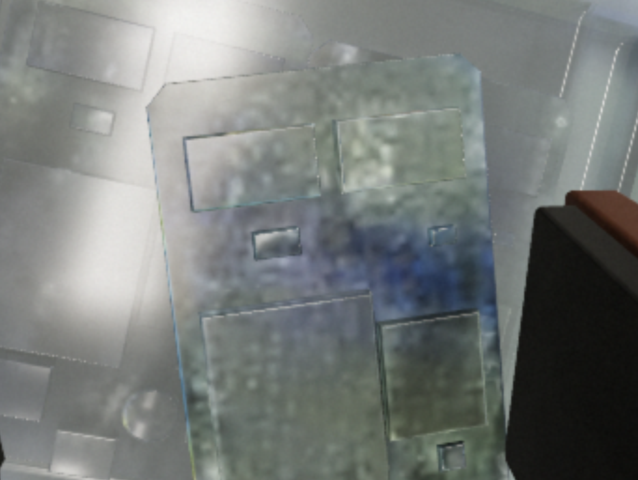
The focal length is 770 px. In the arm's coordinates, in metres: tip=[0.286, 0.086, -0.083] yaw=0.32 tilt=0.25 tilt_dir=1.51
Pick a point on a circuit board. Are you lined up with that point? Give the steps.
Circuit board: at (295, 424)
Spot straight below the gripper: (235, 302)
Error right in the image ≈ 0.005 m
Error up in the image ≈ -0.012 m
Image right, in the arm's axes = (cos(yaw), sin(yaw)) = (cos(0.32), sin(0.32)) = (0.949, 0.315)
Image up, in the arm's axes = (-sin(yaw), cos(yaw)) = (-0.315, 0.949)
Move = error right × image right + error up × image up = 0.005 × (0.949, 0.315) + (-0.012) × (-0.315, 0.949) = (0.009, -0.010) m
New position = tip + move = (0.286, 0.086) + (0.009, -0.010) = (0.295, 0.076) m
Distance to move = √(0.009² + (-0.010)²) = 0.013 m
Lined up (within 0.02 m)? 0.013 < 0.02, so yes
